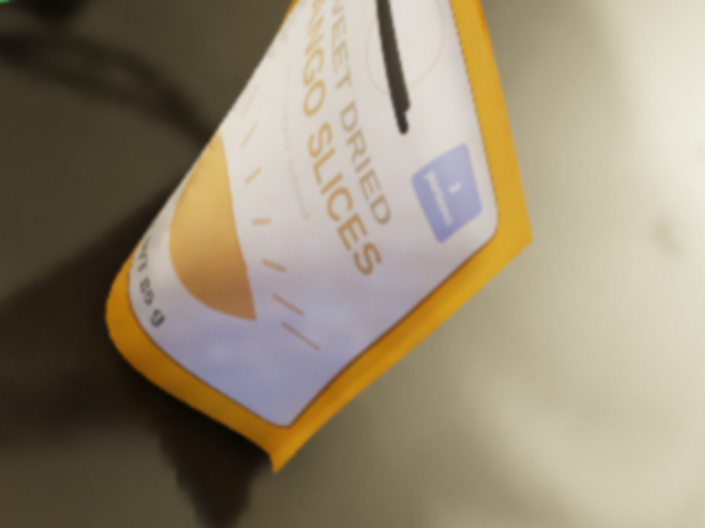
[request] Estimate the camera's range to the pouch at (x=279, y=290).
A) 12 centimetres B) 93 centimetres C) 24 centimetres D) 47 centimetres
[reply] B)
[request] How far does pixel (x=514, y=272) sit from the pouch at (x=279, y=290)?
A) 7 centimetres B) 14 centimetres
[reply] B)
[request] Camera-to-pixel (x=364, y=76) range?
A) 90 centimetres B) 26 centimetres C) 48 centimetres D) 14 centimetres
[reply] A)
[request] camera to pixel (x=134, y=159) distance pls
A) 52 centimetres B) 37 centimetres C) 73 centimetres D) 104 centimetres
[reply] D)
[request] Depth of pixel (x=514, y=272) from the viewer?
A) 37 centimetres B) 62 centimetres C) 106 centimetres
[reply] C)
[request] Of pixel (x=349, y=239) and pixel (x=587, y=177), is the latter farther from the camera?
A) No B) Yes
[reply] B)
